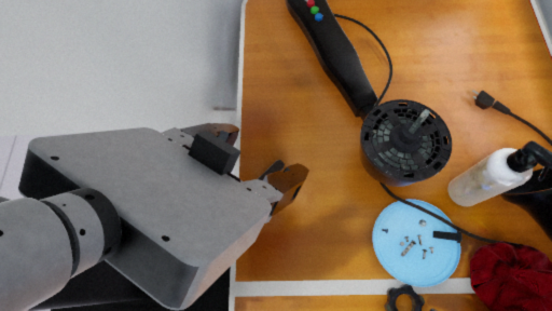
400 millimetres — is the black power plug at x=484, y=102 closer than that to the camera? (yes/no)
no
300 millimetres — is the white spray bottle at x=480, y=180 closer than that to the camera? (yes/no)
no
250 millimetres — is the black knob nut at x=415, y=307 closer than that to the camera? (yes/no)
no
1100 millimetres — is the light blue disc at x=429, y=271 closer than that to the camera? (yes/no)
yes
